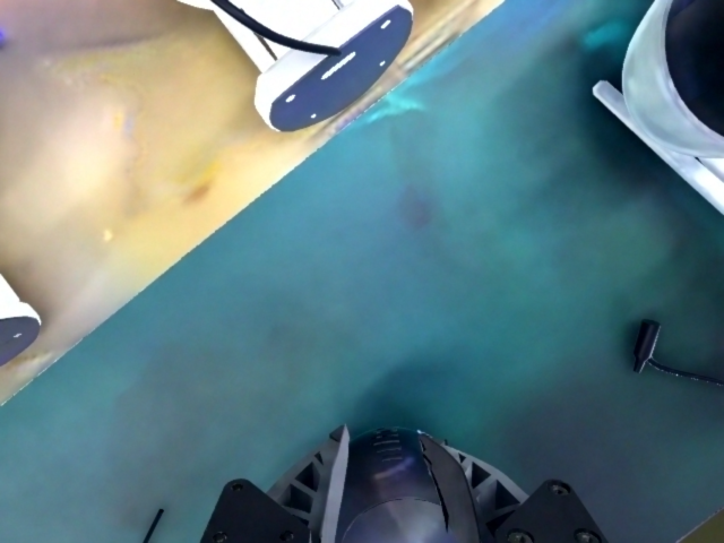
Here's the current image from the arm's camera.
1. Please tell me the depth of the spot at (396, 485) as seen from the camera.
The camera sees the spot at (396, 485) at a depth of 257 millimeters.
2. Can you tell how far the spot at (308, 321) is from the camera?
The estimated depth of the spot at (308, 321) from the camera is 333 millimeters.
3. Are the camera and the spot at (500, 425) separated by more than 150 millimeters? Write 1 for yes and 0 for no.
1
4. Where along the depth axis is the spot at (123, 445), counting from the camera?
The distance from the camera to the spot at (123, 445) comes out to 338 millimeters.
